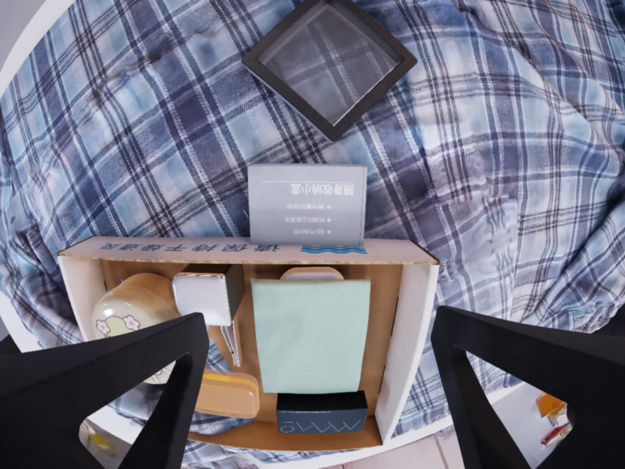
How far is the silver nail clipper at pixel column 233, row 345 to the green rectangular slab at pixel column 292, row 349?
1: 4.7 cm
2: 2.6 cm
1: 4.7 cm
Less than 6.3 cm from the camera: is that where the small gray box at pixel column 311, row 206 is?
1: No
2: Yes
1: No
How far is the spot at pixel column 241, row 281 from where the picture was taken?
1: 31.6 cm
2: 57.4 cm
3: 17.4 cm
4: 9.6 cm
3: 17.4 cm
distance camera the silver nail clipper at pixel column 233, row 345
1: 18.9 cm
2: 12.0 cm
3: 4.8 cm
4: 7.6 cm
1: 18.9 cm
So is the spot at pixel column 370, row 227 further from the camera than 9 cm, would you say?
1: Yes
2: No
1: Yes
From the camera, how far is the spot at pixel column 602, row 143?
1: 56.2 cm
2: 13.7 cm
3: 27.7 cm
2: 13.7 cm
What's the 3D distance the small gray box at pixel column 311, row 206 to the spot at pixel column 370, row 227?
1: 8.0 cm
2: 4.7 cm
3: 23.2 cm
4: 13.6 cm
2: 4.7 cm
